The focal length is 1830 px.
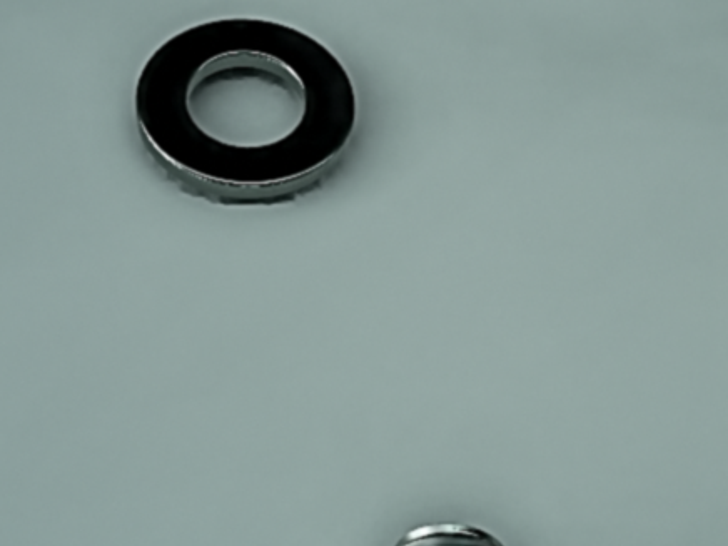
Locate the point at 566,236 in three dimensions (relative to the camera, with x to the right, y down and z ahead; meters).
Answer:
(0.018, -0.003, 0.161)

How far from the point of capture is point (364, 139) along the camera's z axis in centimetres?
16.6

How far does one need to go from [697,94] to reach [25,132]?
0.062 metres

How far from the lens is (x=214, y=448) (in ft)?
0.479

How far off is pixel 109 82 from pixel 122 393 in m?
0.034

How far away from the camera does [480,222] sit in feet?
0.529

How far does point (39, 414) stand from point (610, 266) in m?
0.051

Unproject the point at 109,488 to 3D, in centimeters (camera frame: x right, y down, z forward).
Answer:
(-2.0, 1.7, 14.3)

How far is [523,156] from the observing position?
6.55 inches

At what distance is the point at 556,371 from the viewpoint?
0.153 meters

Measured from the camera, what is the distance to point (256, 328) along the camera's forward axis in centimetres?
15.3

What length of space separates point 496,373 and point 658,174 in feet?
0.090

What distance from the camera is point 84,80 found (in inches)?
6.61

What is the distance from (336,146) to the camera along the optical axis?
16.2cm
